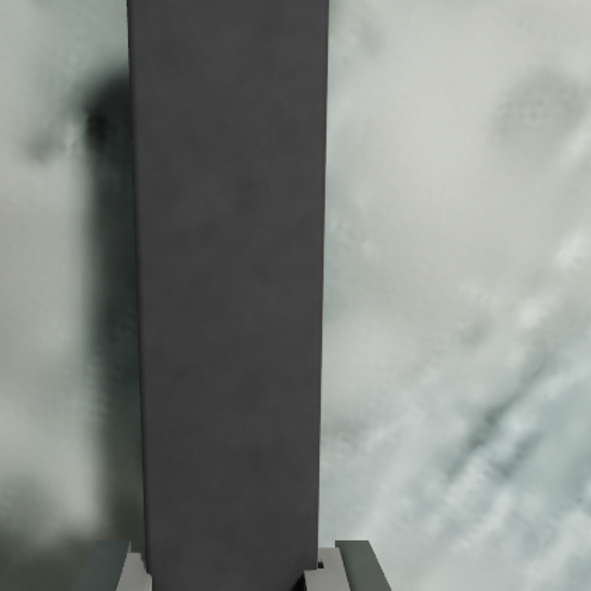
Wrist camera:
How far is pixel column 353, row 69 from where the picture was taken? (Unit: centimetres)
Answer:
10.1 cm.
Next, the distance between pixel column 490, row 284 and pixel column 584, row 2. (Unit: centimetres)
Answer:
4.1 cm.
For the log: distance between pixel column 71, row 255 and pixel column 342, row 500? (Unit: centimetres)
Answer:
5.8 cm.
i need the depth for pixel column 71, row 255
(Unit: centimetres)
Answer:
10.2 cm.
